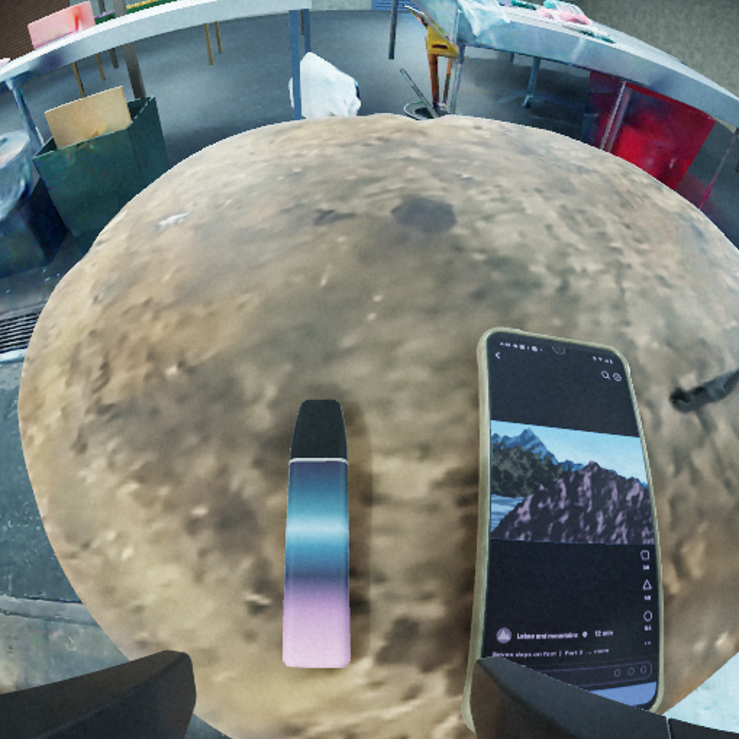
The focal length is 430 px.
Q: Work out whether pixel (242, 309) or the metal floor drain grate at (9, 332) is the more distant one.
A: metal floor drain grate at (9, 332)
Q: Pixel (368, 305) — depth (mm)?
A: 209
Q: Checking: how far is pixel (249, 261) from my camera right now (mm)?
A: 228
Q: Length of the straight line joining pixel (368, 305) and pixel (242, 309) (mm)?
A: 63
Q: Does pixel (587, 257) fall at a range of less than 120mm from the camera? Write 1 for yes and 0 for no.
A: 0
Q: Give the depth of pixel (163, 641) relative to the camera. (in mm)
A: 114
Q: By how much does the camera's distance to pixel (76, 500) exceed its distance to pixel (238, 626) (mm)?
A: 21
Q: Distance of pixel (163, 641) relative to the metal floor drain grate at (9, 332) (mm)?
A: 1855
